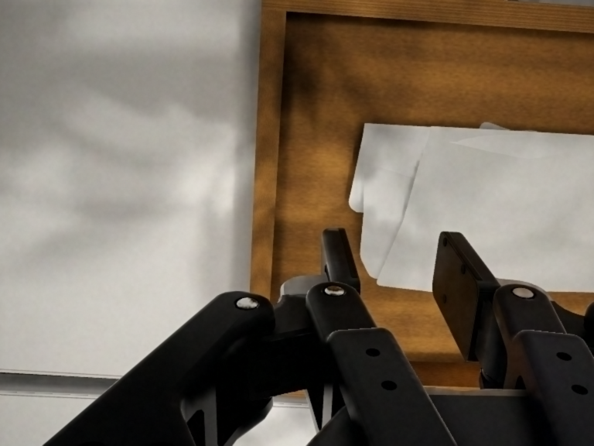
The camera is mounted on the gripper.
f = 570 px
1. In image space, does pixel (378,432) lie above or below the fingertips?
below
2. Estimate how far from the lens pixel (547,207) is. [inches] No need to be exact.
9 inches
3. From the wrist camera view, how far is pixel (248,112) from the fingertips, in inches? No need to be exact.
3 inches
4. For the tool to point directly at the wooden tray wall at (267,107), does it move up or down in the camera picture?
up
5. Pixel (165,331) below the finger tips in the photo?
yes
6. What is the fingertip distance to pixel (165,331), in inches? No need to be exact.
5 inches
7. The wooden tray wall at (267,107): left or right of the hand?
left
